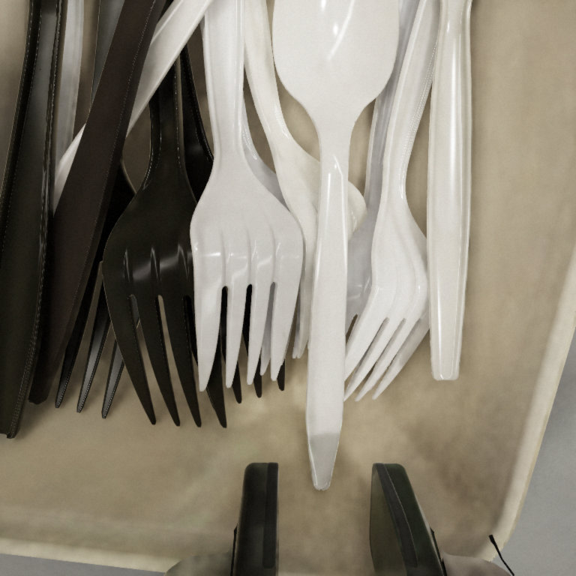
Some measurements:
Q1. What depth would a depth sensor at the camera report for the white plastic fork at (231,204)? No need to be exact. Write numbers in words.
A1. Thirteen centimetres.

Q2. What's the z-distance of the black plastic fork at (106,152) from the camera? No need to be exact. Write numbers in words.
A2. Thirteen centimetres.

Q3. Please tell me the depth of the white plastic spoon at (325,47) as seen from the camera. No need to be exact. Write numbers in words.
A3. Fourteen centimetres.

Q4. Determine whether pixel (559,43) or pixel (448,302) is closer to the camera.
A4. Pixel (559,43).

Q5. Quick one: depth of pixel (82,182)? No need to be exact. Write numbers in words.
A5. Thirteen centimetres.

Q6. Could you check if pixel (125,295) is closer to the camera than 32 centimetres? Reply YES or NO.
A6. YES.

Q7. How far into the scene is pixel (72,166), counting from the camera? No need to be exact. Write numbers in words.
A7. Thirteen centimetres.

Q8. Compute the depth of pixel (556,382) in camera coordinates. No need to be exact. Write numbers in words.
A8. Twelve centimetres.

